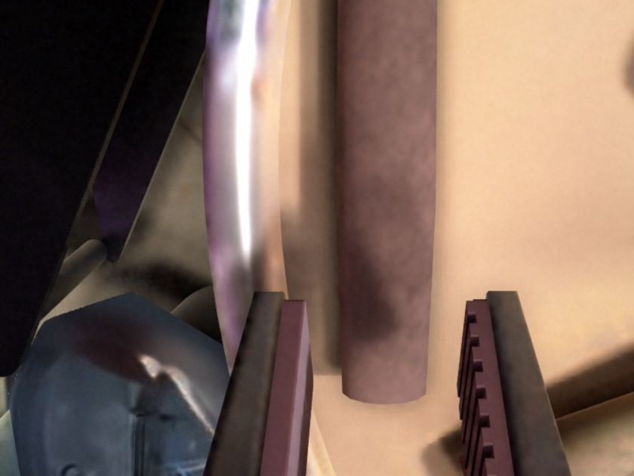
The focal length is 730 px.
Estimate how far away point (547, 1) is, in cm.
12.6
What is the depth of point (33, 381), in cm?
59.4
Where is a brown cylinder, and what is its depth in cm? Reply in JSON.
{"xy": [402, 41], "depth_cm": 11.7}
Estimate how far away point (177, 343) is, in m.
0.582
